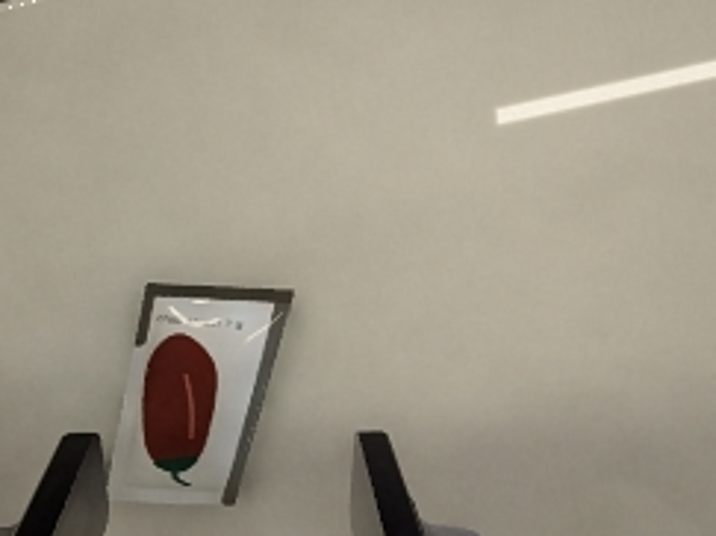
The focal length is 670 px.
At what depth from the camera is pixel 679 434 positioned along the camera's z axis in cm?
19.6

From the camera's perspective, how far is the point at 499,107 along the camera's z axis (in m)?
0.162

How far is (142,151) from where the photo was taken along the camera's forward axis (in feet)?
0.495

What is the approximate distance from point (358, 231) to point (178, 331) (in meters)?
0.049

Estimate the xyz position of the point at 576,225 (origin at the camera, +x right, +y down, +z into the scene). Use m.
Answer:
(0.050, -0.009, 0.173)

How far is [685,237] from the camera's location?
179 mm

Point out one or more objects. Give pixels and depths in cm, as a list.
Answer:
- small packet [210, 375]: 16.0 cm

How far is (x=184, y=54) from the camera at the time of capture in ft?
0.483

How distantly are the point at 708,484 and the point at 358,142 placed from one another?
0.461ft

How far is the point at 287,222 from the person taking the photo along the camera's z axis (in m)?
0.161

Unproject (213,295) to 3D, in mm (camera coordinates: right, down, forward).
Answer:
(-36, 7, 160)

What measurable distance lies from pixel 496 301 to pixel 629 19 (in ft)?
0.218

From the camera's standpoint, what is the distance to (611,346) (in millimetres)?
184

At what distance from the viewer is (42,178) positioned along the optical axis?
0.487 ft

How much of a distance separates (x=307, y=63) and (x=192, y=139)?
0.098 feet
